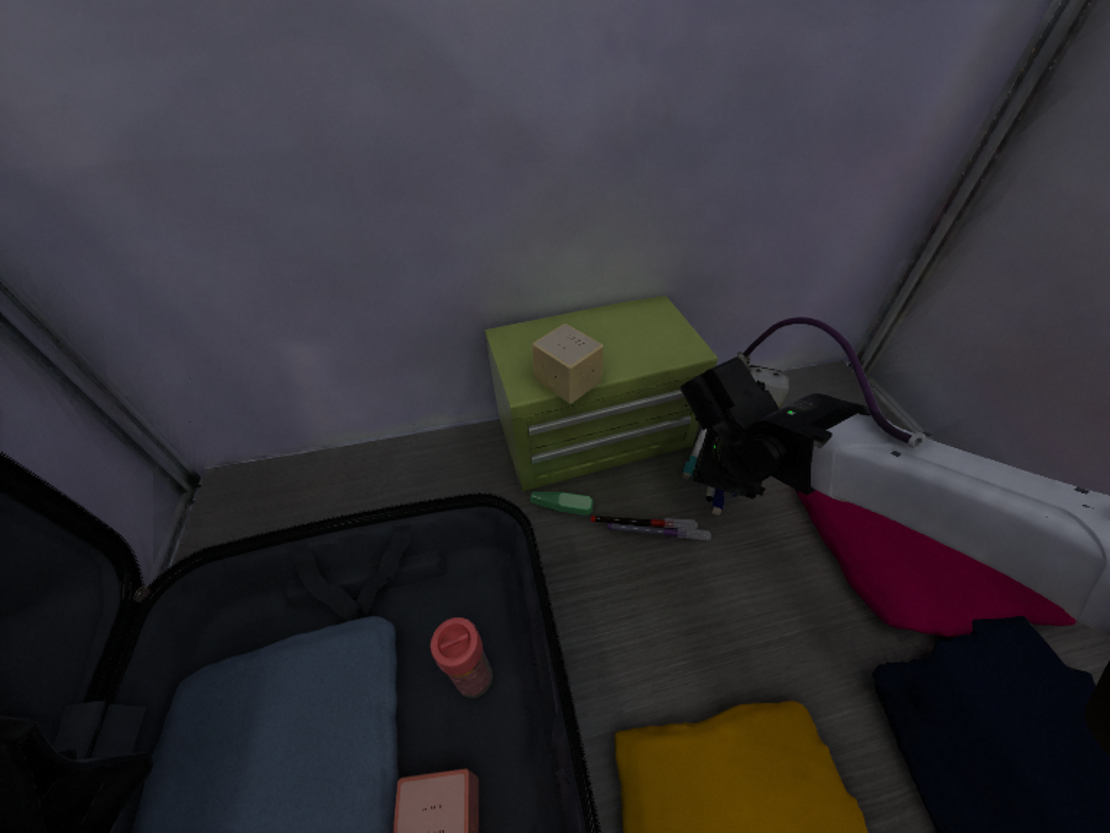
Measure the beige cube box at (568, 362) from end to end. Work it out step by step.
Physical size ~ 9.4 cm
Opposite edges: (536, 341), (599, 383)
Size in the image = sqrt((599 - 536)**2 + (383 - 341)**2) = 76 px
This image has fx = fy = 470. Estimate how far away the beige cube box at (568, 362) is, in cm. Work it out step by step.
Depth = focal length * physical size / size in the image = 470 * 9.4 / 76 = 58.1 cm
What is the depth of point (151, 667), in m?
0.47
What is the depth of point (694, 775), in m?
0.44
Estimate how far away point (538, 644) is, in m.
0.48
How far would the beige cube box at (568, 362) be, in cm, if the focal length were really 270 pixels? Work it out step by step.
Depth = focal length * physical size / size in the image = 270 * 9.4 / 76 = 33.4 cm
